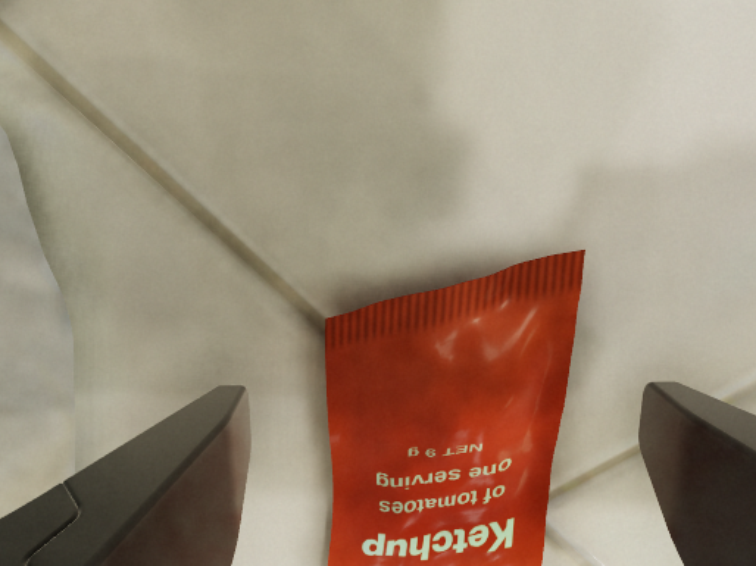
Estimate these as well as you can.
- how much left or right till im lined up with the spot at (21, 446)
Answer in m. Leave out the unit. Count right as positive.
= -0.064
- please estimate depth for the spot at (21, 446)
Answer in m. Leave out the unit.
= 0.119
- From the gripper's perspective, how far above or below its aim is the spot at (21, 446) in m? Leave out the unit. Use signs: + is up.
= -0.008
